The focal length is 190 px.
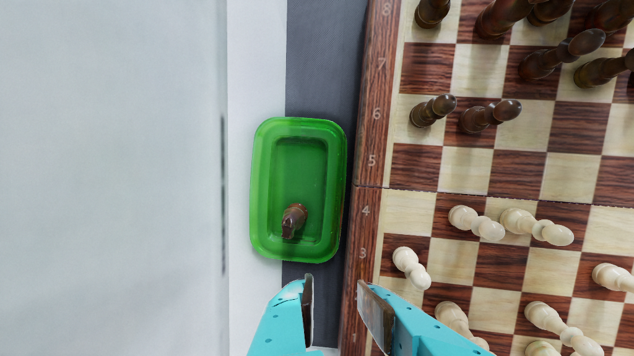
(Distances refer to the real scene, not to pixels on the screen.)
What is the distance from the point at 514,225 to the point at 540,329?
0.078 metres

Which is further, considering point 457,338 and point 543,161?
point 543,161

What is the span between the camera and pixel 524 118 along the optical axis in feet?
0.377

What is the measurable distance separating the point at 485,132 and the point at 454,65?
0.045 meters

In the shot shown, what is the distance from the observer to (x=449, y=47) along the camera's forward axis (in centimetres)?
11.5

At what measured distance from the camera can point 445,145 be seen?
0.119 meters

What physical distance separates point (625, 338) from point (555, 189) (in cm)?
10.8

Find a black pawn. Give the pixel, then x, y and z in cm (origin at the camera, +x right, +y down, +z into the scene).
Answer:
(442,105), at (6.0, -3.5, 9.1)

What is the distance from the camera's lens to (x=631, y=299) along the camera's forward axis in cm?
11.9

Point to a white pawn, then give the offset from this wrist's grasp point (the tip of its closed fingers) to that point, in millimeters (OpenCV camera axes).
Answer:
[403, 256], offset (51, -3, 26)

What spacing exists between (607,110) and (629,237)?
3.08 inches

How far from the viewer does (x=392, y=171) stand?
12.3 centimetres

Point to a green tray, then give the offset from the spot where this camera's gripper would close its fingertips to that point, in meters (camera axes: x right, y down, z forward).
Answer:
(312, 173), offset (-0.006, -0.056, 0.059)

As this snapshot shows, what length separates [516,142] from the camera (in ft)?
0.381

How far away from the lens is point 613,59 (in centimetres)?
9.8

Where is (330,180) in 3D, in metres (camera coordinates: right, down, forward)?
(0.011, 0.002, 0.146)

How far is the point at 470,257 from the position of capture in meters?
0.124

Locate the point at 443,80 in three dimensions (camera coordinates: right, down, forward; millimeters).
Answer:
(77, -60, 116)

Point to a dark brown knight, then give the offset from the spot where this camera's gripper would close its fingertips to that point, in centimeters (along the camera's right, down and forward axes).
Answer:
[298,213], offset (-1.6, -2.7, 4.0)

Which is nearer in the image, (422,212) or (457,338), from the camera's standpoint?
(457,338)
